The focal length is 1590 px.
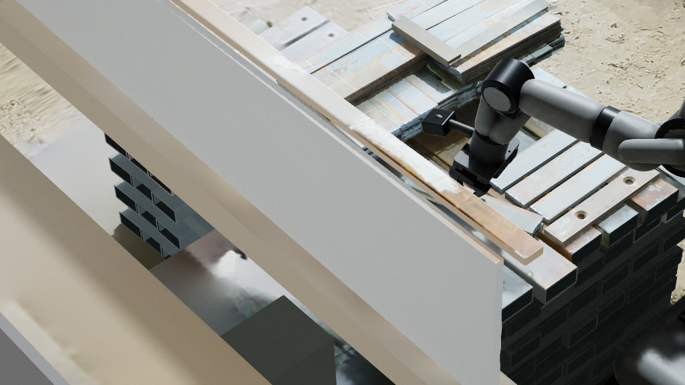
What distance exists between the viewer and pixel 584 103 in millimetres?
2259

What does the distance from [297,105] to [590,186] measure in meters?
0.561

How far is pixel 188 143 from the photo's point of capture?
2.642m

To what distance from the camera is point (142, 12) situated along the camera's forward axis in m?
2.533

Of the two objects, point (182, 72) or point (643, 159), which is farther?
point (182, 72)

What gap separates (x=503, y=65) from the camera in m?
2.312

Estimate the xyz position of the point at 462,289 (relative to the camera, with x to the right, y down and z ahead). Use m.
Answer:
(0.162, 0.130, 2.145)

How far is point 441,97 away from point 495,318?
24.41 inches

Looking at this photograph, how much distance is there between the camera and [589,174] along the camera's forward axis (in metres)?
2.591

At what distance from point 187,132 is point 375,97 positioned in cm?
31.7

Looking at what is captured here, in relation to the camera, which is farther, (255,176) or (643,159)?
(255,176)

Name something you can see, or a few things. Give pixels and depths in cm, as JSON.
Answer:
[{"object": "large beam", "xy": [254, 116], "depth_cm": 239.4}, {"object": "light blue bar", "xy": [591, 181], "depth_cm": 257.9}]

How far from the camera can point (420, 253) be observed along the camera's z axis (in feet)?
7.185

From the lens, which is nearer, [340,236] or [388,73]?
[340,236]

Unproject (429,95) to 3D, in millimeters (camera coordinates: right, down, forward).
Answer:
(145, -162, 2649)

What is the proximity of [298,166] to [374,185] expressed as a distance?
0.195 m

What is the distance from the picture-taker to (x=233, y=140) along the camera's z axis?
2.495 meters

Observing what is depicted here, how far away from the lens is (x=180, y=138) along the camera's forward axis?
8.723 ft
